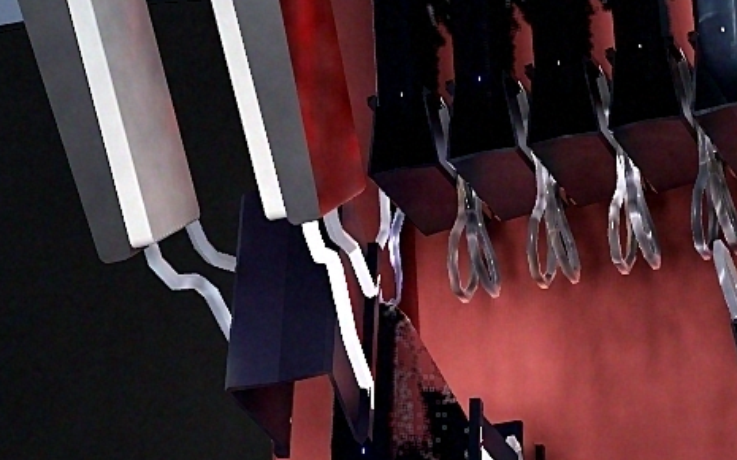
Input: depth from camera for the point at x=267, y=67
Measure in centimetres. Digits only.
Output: 35.8
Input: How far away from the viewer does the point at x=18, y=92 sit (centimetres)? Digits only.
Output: 114.9
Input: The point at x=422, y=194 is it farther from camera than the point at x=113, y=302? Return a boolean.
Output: False
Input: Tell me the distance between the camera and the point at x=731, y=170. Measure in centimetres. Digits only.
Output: 58.1
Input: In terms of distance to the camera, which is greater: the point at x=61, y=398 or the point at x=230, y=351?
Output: point at x=61, y=398
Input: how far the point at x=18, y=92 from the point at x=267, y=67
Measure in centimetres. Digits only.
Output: 80.2
